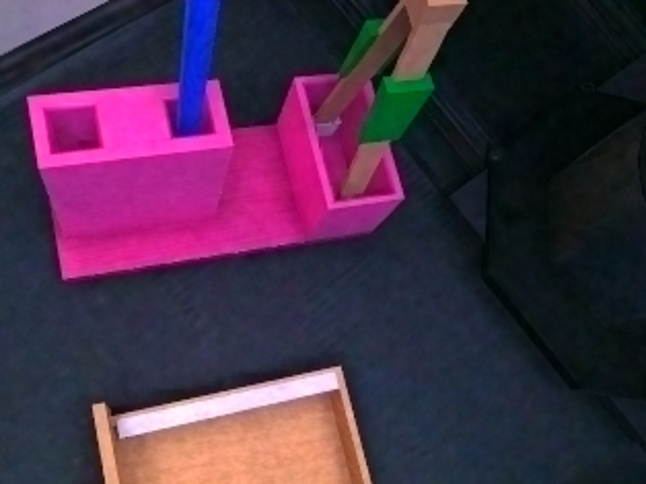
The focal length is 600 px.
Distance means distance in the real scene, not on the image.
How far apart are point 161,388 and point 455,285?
0.193 m

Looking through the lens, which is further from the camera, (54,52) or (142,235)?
(54,52)

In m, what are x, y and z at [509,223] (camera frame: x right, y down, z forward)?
(0.111, -0.009, 0.382)

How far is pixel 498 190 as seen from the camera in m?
0.388

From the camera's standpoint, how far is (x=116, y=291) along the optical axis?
0.327 m

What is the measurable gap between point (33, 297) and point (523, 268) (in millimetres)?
283

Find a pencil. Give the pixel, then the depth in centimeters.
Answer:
[188, 116], 26.3 centimeters

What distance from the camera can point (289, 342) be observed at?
345 mm

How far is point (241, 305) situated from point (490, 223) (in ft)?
0.519

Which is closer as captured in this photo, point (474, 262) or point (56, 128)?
point (56, 128)

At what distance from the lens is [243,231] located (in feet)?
1.155

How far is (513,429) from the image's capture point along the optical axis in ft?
1.199

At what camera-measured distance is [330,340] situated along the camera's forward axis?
0.353 meters

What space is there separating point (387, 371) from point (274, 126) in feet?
0.542

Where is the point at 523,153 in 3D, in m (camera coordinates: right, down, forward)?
(0.124, -0.053, 0.403)

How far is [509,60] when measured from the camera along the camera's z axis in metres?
0.464

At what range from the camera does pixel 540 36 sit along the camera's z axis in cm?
48.0

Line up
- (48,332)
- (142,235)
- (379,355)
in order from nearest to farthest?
(48,332)
(142,235)
(379,355)
